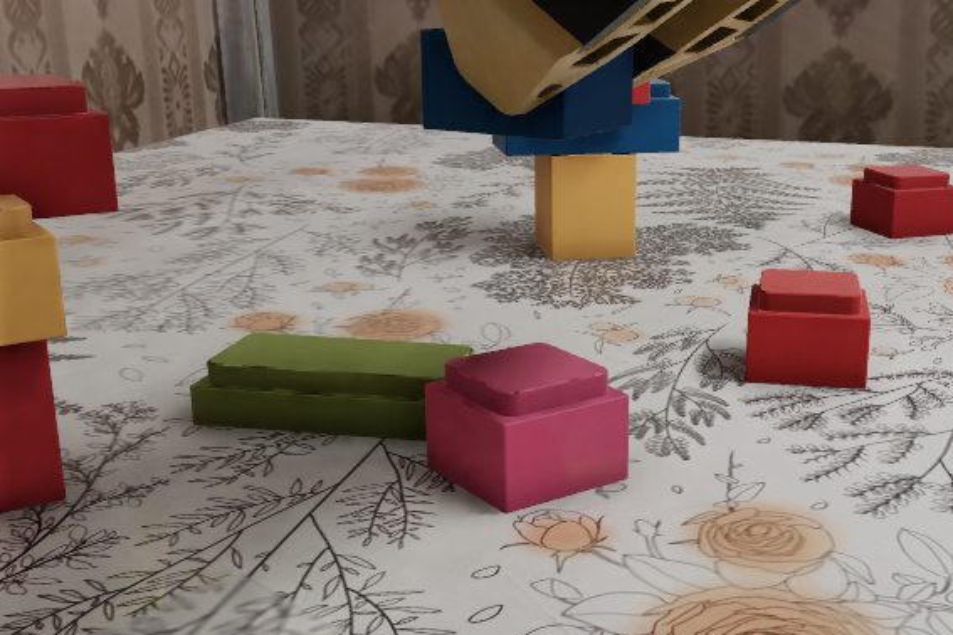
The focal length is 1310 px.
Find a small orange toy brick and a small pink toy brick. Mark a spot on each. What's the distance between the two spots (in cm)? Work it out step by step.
Small orange toy brick: pixel (572, 229), depth ~ 47.5 cm
Small pink toy brick: pixel (542, 429), depth ~ 26.4 cm
Offset in the image plane ~ 6.2 cm
Depth offset = 47.5 - 26.4 = 21.1 cm
Total distance = sqrt(offset in the image plane**2 + depth offset**2) = sqrt(6.2**2 + 21.1**2) = 22.0 cm
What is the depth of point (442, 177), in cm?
64.4
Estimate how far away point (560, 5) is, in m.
0.213
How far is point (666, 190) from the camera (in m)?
0.619
